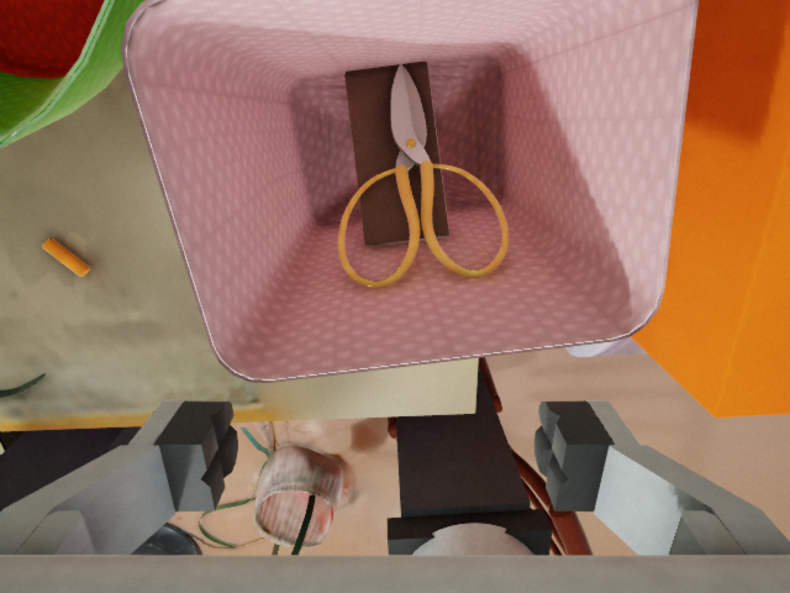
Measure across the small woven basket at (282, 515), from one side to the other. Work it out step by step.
Real span: about 23.0 cm
Edge pixels: (258, 491), (334, 514)
Span in the image = sqrt((334 - 258)^2 + (514 - 491)^2) = 79 px
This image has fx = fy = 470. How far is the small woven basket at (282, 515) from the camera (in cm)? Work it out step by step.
Depth = focal length * real span / span in the image = 470 * 23.0 / 79 = 136.8 cm
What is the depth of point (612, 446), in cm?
9.1
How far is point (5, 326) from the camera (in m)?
0.495
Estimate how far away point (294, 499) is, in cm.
153.2
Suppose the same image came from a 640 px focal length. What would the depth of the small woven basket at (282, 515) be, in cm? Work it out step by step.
Depth = focal length * real span / span in the image = 640 * 23.0 / 79 = 186.3 cm
